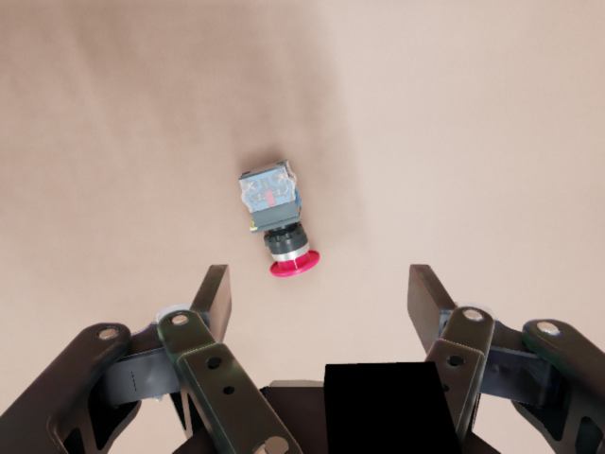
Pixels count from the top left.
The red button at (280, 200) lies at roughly 28 cm from the camera.
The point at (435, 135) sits 29 cm from the camera.
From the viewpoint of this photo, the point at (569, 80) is 27 cm away.
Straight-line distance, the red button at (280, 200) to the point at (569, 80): 21 cm.
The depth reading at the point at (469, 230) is 31 cm.
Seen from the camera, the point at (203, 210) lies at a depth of 31 cm.
